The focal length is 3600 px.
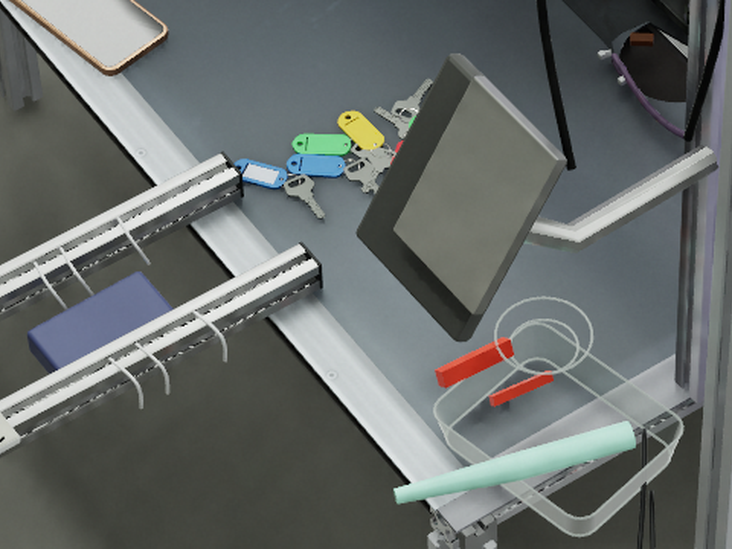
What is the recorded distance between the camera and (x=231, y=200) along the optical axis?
2.99 meters

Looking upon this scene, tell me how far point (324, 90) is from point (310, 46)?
5.4cm

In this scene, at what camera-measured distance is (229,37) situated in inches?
122.81

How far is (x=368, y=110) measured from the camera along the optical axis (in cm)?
305.8

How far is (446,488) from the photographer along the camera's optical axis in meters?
2.75

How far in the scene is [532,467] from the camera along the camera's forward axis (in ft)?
9.03

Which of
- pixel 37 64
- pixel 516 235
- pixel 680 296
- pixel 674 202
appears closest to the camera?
pixel 516 235

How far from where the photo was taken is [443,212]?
256.4 centimetres

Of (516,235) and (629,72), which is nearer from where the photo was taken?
(516,235)

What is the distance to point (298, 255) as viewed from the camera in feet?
9.57

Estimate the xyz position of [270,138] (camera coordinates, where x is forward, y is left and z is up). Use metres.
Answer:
(3.043, 0.081, 0.115)

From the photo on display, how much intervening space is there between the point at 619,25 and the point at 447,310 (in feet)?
1.98

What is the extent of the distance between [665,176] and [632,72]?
0.50m

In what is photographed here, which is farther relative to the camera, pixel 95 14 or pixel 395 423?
pixel 95 14

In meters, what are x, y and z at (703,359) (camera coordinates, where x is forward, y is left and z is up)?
(2.804, -0.263, -0.066)

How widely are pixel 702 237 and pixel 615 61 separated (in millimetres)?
401

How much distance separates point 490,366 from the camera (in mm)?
2827
